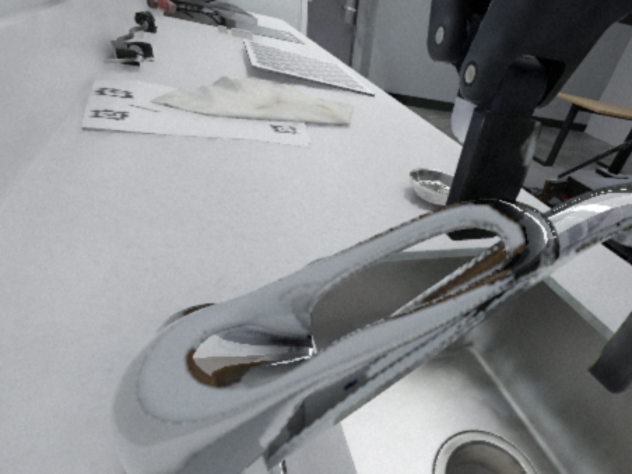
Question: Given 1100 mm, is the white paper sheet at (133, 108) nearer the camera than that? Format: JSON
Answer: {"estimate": true}

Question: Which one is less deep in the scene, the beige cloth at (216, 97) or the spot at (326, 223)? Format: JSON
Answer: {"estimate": "spot at (326, 223)"}

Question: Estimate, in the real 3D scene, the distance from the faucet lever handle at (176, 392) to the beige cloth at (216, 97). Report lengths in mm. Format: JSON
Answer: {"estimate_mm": 643}

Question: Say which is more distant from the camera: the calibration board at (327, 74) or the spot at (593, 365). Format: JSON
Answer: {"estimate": "calibration board at (327, 74)"}

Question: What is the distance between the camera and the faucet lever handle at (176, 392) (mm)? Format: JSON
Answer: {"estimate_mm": 91}

